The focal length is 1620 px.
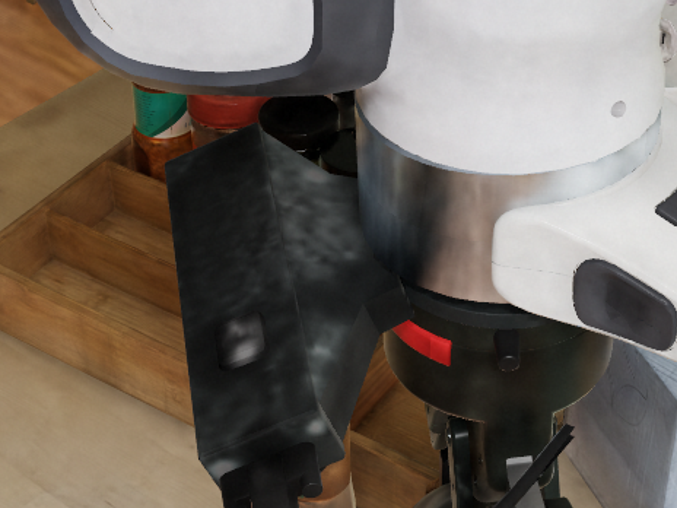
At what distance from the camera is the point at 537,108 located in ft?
1.39

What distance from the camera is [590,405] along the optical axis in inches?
34.78

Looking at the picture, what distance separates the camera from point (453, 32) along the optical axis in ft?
1.35

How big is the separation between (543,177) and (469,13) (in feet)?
0.18

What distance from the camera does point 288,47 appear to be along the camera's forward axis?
1.355 ft

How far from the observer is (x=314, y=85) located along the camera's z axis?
1.388ft

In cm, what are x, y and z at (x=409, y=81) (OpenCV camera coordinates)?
(1.9, -4.6, 43.1)

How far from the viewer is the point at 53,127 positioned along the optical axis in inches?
47.91

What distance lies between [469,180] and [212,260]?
0.09 metres

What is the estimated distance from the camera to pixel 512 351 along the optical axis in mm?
470

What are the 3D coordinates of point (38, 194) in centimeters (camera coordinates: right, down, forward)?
(-21.4, -4.2, 115.1)

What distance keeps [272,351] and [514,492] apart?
7.7 centimetres

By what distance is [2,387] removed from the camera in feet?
3.26

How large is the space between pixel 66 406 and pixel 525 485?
588mm

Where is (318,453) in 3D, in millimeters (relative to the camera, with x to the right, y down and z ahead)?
(-5, 54, 435)

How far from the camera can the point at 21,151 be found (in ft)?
3.92
